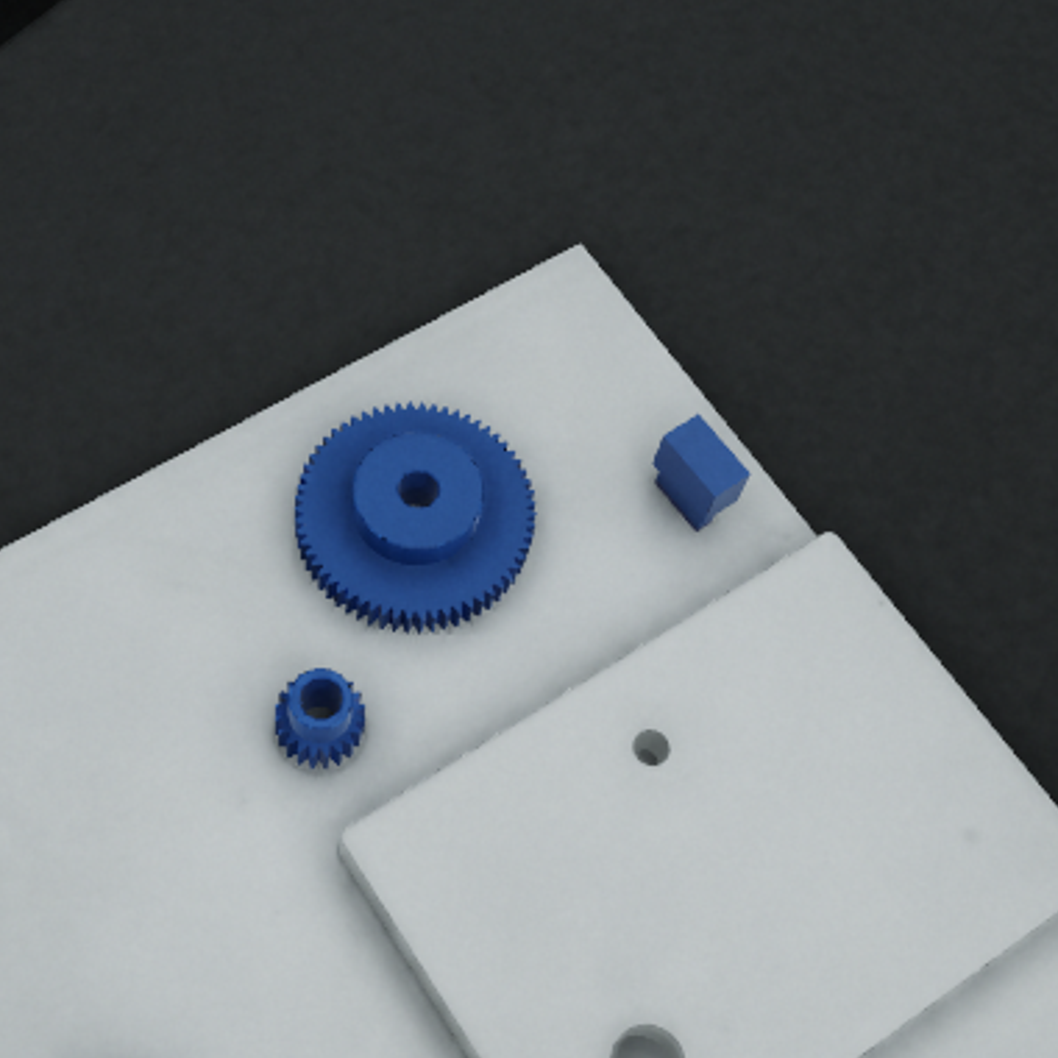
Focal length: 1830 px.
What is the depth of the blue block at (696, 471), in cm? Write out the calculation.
Real span ≈ 2.5 cm
Edges: (664, 434), (726, 506)
Span in the image = √((726 - 664)² + (506 - 434)²) = 95 px
Depth = focal length × real span / span in the image = 1830 × 2.5 / 95 = 48.2 cm
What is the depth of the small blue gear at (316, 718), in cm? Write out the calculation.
Real span ≈ 2.1 cm
Edges: (275, 718), (364, 718)
Span in the image = 364 - 275 = 89 px
Depth = focal length × real span / span in the image = 1830 × 2.1 / 89 = 43.2 cm
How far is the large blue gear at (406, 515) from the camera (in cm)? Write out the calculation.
Real span ≈ 6.1 cm
Edges: (298, 489), (528, 546)
Span in the image = √((528 - 298)² + (546 - 489)²) = 237 px
Depth = focal length × real span / span in the image = 1830 × 6.1 / 237 = 47.1 cm
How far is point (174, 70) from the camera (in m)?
0.555
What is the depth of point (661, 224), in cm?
53.9
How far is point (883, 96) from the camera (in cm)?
56.5
